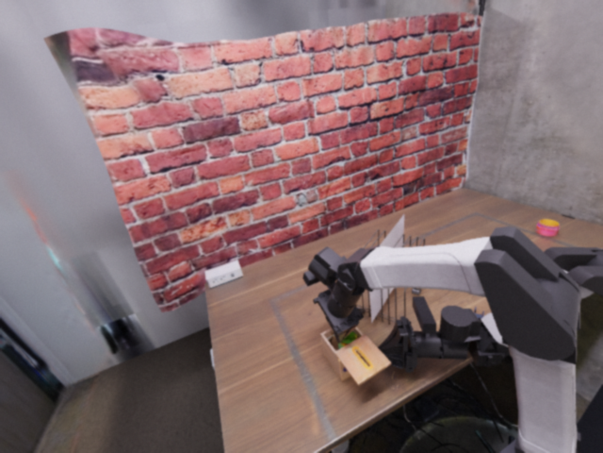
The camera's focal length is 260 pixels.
(1) How far back from the lens is the white power outlet box seen at (230, 269)?
Solution: The camera is 1050 mm from the white power outlet box seen at (230, 269).
(2) Which object, pixel (61, 20) or the wooden box seen at (350, 363), has more distance to the camera?
Solution: Pixel (61, 20) sits farther back.
(3) For my depth test, please say which of pixel (344, 347) and pixel (306, 255) is the farther object.
Solution: Pixel (306, 255), it's more distant.
(4) Judge whether pixel (541, 382) lies more than 730 mm away from the camera. True or false?
Solution: False.
(5) What's the depth to pixel (304, 262)?
Solution: Its depth is about 1093 mm.
